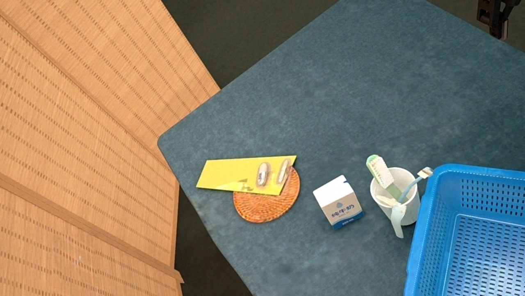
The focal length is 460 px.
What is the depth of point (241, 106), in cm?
119.7
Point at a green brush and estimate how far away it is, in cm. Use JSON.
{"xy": [382, 170], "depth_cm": 80.0}
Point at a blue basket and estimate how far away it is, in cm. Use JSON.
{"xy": [438, 182], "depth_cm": 77.8}
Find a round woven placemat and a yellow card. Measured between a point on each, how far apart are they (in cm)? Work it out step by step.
Round woven placemat: pixel (249, 203), depth ≈ 101.2 cm
Yellow card: pixel (242, 174), depth ≈ 105.8 cm
Offset in the image plane ≈ 6.3 cm
Depth offset = 105.8 - 101.2 = 4.6 cm
Distance = √(offset in the image plane² + depth offset²) = √(6.3² + 4.6²) = 7.8 cm
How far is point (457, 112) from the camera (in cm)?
95.3
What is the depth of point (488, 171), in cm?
74.9
